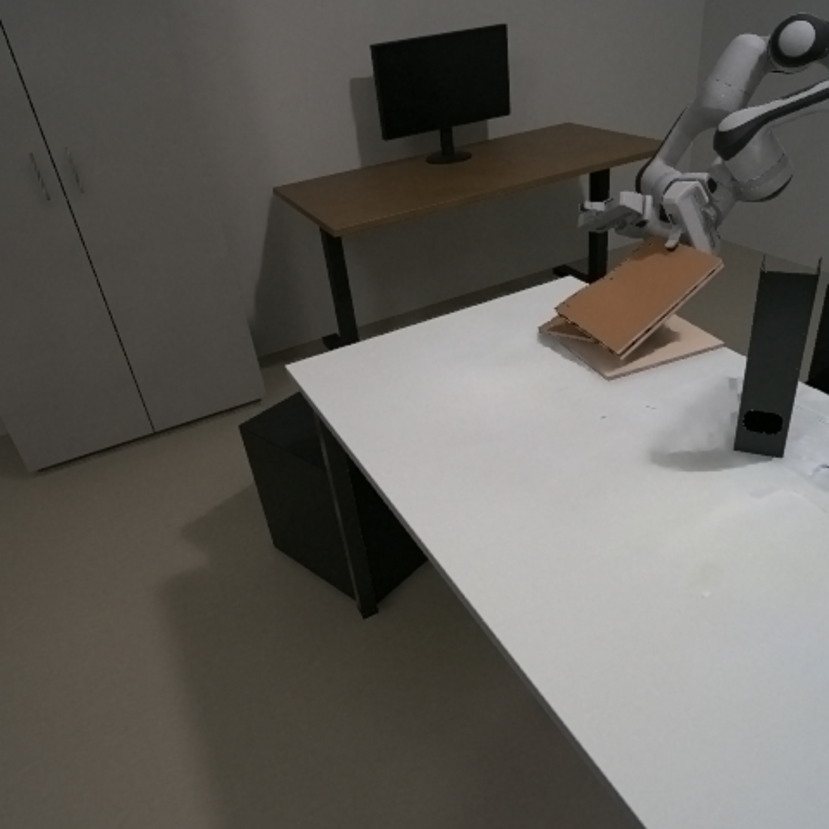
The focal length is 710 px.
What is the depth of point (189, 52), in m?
2.61
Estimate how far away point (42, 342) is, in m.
2.39
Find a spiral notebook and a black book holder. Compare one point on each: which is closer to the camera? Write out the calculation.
Spiral notebook: pixel (670, 273), depth ≈ 137.7 cm
Black book holder: pixel (781, 353), depth ≈ 100.6 cm
Compare the depths: 100.6 < 137.7
Closer to the camera: black book holder
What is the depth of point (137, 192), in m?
2.32
